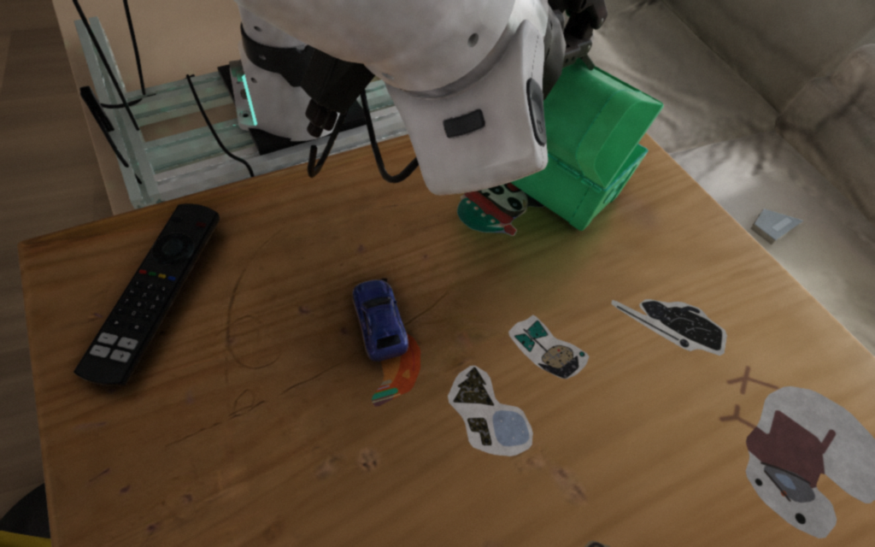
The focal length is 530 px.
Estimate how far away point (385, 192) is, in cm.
50.2
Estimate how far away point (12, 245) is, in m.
1.52
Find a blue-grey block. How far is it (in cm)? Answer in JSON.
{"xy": [779, 224], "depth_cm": 122.5}
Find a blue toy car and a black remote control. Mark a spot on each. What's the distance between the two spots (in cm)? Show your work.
Blue toy car: at (389, 342), depth ≈ 39.1 cm
Black remote control: at (185, 244), depth ≈ 42.7 cm
Gap in the image plane ≈ 18.4 cm
Depth gap = 42.7 - 39.1 = 3.6 cm
Total distance = √(gap in the image plane² + depth gap²) = √(18.4² + 3.6²) = 18.7 cm
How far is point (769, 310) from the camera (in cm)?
46.2
